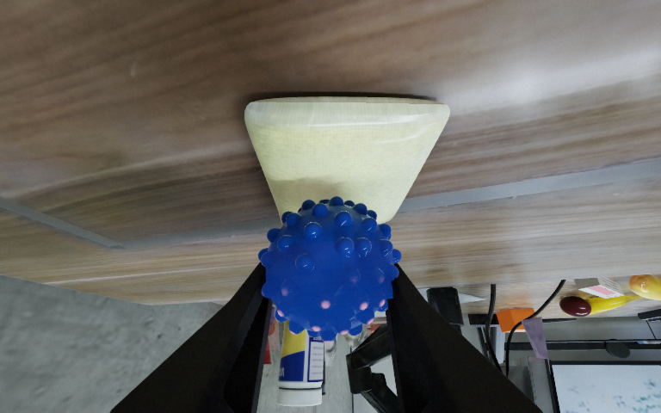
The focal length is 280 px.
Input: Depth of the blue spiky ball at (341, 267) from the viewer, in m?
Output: roughly 0.101 m
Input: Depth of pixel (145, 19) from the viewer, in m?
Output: roughly 0.090 m
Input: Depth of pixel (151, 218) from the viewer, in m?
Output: roughly 0.212 m
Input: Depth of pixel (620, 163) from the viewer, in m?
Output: roughly 0.154 m
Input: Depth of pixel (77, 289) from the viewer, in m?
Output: roughly 0.417 m
